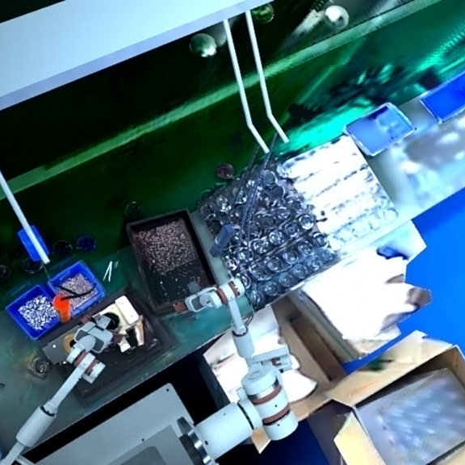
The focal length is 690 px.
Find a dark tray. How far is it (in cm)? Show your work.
Location: (207, 274)
Edge pixels: (139, 268), (204, 246)
Size in pixels = sqrt((204 - 139)^2 + (268 - 246)^2) = 69 px
True size ≈ 22.8 cm
Depth = focal length * true size / size in pixels = 690 * 22.8 / 69 = 228.0 cm
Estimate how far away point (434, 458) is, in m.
2.677
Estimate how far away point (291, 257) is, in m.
2.478
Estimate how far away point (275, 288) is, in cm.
243.5
